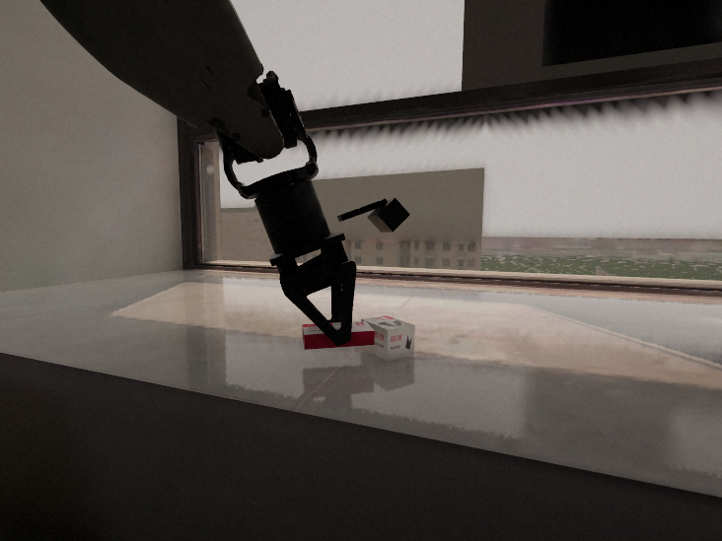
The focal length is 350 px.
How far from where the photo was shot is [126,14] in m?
0.20

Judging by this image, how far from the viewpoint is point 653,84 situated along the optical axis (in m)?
0.72

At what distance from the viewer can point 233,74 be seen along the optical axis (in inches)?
9.50

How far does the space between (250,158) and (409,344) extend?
0.777ft

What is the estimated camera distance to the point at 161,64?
22.2 cm

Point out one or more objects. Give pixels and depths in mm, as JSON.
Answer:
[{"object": "small white box", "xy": [390, 348], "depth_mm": 347}, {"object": "staple box", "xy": [359, 336], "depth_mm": 338}]

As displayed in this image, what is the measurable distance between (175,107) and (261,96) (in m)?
0.06

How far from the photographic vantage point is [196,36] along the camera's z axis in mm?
219

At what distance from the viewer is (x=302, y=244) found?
307 millimetres

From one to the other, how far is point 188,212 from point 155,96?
100.6 centimetres

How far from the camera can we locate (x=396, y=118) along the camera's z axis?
898 mm

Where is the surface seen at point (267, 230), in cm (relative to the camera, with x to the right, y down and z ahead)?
(-8.5, -3.7, 31.6)

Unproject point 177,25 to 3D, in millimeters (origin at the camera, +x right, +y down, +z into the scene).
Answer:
(-114, -152, 211)

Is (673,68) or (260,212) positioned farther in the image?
(673,68)

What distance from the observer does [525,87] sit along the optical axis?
784 millimetres

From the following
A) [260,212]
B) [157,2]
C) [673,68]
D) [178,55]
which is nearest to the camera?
[157,2]
